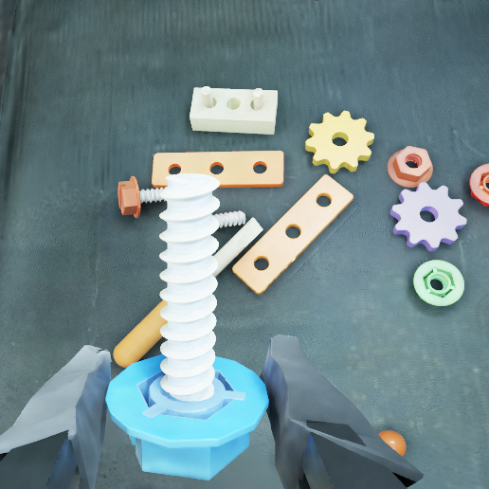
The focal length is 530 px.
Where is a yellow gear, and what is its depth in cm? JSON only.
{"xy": [349, 158], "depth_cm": 42.9}
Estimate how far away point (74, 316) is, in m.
0.431
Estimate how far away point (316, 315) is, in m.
0.404
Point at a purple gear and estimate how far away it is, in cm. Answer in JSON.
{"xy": [441, 231], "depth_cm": 40.0}
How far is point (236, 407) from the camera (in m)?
0.108
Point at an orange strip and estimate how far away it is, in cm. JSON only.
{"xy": [230, 161], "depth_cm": 44.7}
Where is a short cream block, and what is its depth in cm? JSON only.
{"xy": [252, 108], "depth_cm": 45.5}
